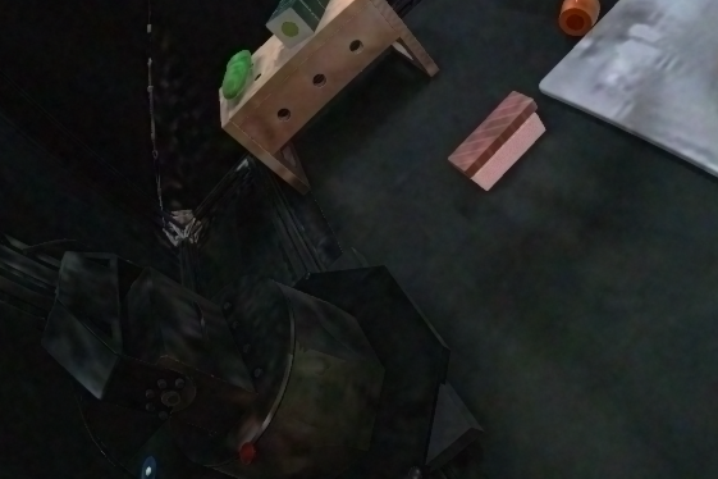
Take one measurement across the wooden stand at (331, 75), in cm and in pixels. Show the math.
True size ≈ 20.3 cm
Endpoints: (249, 151), (396, 15)
Size in the image = sqrt((396 - 249)^2 + (151 - 15)^2) = 200 px
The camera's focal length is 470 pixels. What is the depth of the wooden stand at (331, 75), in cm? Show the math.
Depth = focal length * true size / size in the image = 470 * 20.3 / 200 = 47.7 cm
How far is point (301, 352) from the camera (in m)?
0.230
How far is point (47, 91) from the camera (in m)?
0.467
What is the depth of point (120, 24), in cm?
48.7
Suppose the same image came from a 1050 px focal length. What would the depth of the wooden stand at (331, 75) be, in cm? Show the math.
Depth = focal length * true size / size in the image = 1050 * 20.3 / 200 = 106.6 cm
